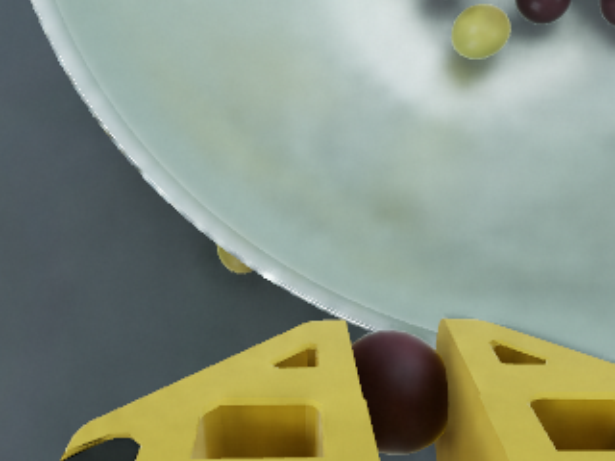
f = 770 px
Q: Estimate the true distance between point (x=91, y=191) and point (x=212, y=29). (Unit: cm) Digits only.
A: 6.5
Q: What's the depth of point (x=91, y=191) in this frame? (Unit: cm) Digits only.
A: 22.2
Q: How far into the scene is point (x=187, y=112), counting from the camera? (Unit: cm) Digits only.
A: 16.3
